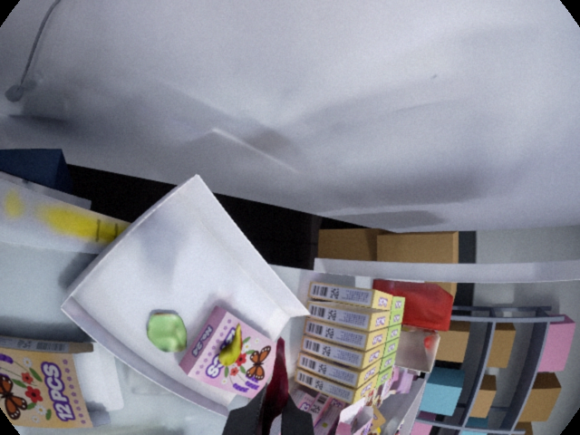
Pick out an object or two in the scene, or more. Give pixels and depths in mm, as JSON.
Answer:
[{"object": "small pink box", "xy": [229, 379], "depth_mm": 173}, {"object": "yellow box", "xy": [370, 301], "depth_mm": 232}, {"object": "white tray", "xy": [184, 275], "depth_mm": 175}, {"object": "yellow-green teardrop trinket", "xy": [225, 357], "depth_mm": 164}, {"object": "dark red scrap", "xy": [274, 387], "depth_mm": 88}]

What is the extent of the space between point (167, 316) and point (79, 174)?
79.9 centimetres

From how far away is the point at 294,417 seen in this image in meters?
0.07

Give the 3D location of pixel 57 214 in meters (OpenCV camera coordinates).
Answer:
(-0.154, -0.002, 0.105)

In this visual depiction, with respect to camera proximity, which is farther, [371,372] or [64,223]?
[371,372]

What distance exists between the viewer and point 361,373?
0.698 feet

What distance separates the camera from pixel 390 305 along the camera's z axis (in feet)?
0.88

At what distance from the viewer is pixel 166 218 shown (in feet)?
0.55

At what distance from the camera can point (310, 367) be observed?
0.834 feet

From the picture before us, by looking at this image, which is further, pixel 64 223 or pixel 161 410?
pixel 161 410

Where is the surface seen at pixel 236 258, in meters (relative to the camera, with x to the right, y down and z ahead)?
(-0.048, 0.037, 0.211)

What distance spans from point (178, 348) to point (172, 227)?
3.87 inches

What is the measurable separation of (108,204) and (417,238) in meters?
1.36

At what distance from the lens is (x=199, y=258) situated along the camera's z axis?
0.19 meters

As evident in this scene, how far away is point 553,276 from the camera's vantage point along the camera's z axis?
0.368 ft

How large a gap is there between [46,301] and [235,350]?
15.3cm

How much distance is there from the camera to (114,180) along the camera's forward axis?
2.268 feet

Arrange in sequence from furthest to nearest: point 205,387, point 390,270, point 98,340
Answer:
point 390,270 → point 205,387 → point 98,340
